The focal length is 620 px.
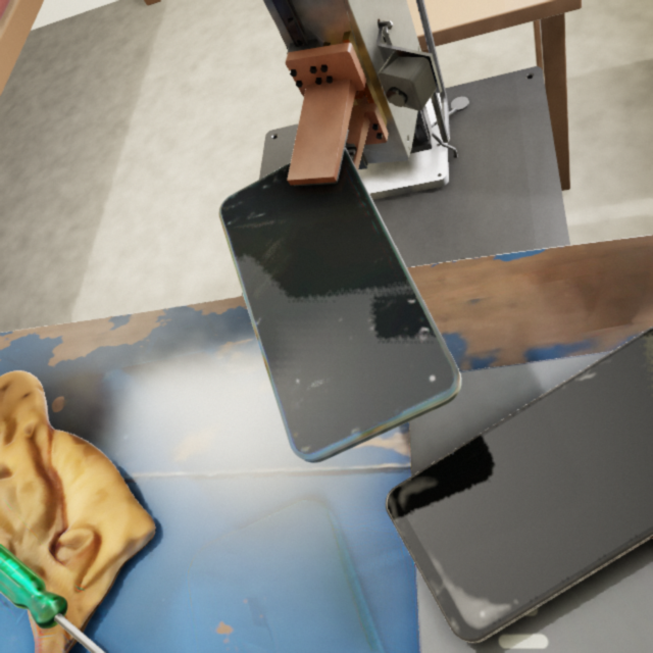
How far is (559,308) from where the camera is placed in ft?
1.15

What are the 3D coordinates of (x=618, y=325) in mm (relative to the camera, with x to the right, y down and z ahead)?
(157, 0, 334)

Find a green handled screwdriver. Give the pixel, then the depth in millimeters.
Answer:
[54,605], 345 millimeters

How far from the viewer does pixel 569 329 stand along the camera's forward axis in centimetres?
34.3

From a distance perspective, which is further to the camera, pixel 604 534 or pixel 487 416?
pixel 487 416

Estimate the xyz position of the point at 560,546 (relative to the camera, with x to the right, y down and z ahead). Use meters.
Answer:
(0.100, 0.094, 0.266)

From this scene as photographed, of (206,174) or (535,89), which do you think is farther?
(206,174)

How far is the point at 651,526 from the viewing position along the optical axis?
258mm

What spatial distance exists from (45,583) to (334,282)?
0.25m

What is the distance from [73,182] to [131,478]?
1749 mm

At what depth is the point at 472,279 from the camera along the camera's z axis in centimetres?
37.9

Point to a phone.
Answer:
(333, 357)

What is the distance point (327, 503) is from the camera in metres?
0.34

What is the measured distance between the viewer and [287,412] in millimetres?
275

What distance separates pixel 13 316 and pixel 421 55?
1.66m

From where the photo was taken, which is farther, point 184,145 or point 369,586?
point 184,145

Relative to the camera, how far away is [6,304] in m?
1.75

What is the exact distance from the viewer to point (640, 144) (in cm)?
128.4

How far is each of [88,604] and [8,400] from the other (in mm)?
157
